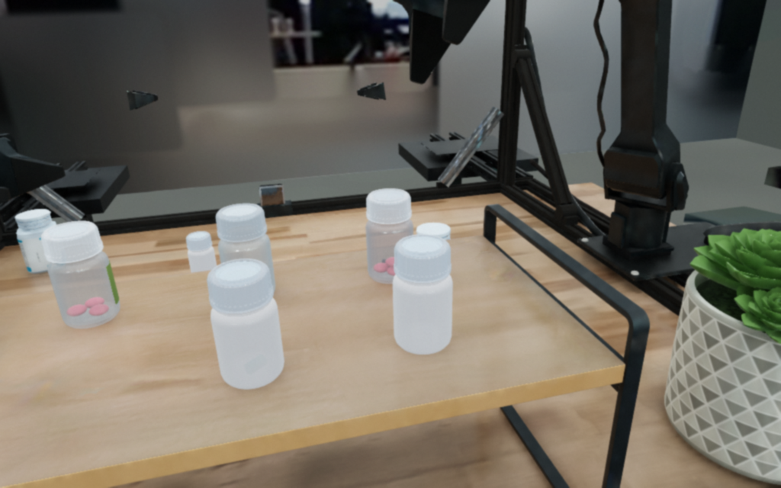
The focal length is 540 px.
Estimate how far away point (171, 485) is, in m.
0.414
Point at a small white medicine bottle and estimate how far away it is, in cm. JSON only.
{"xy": [236, 339], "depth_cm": 27.0}
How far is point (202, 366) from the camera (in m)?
0.305
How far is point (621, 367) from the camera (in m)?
0.296
